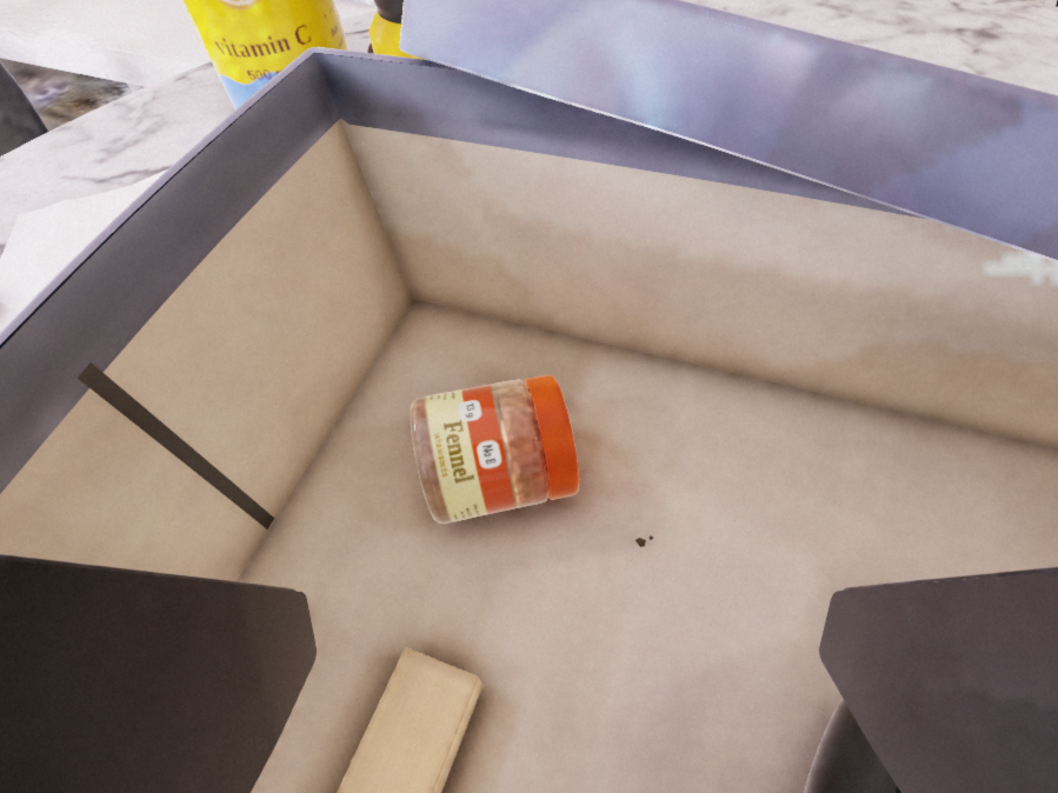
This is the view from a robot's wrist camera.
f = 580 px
What's the small jar seen at column 471, row 464's width? -> 4.1 cm
Checking: how far is the small jar seen at column 471, row 464 from my camera right now? -> 18.5 cm
I need the actual distance from the small jar seen at column 471, row 464 to the wooden block seen at column 420, row 708, not the on-screen one. -> 7.4 cm
